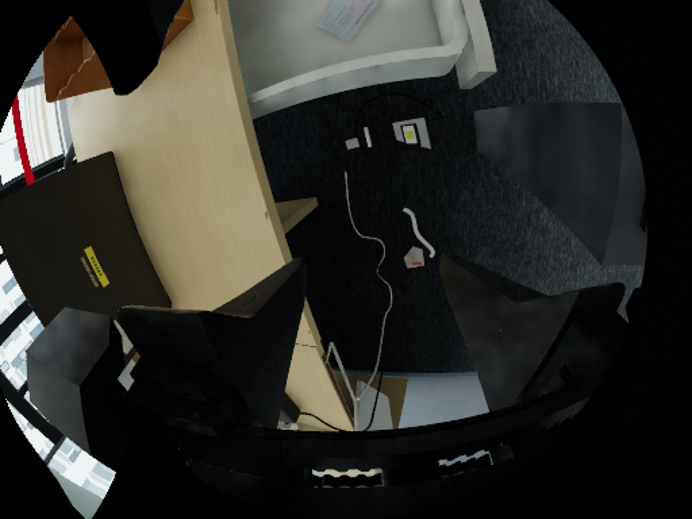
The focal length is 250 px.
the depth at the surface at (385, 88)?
71.4 cm
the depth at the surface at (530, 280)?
89.3 cm
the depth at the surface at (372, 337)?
135.3 cm
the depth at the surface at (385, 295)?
117.0 cm
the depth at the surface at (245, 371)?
5.6 cm
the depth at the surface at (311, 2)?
20.9 cm
